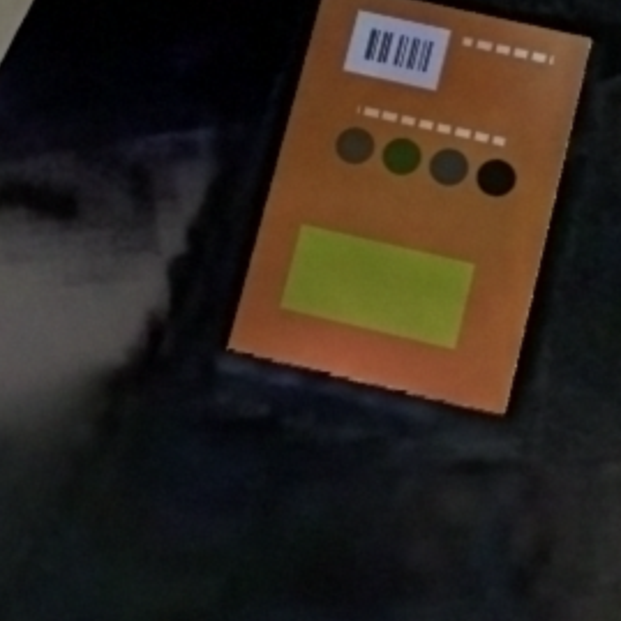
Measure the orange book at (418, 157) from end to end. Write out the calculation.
True size ≈ 19.0 cm
Edges: (365, 382), (454, 7)
Size in pixels = √((454 − 365)² + (382 − 7)²) = 385 px
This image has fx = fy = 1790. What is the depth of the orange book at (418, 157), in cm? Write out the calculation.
Depth = focal length × true size / size in pixels = 1790 × 19.0 / 385 = 88.3 cm
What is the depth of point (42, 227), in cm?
85.9
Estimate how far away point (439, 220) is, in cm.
84.2
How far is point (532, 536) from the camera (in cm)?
81.1
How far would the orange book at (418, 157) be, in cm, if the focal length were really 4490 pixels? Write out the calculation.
Depth = focal length × true size / size in pixels = 4490 × 19.0 / 385 = 221.6 cm
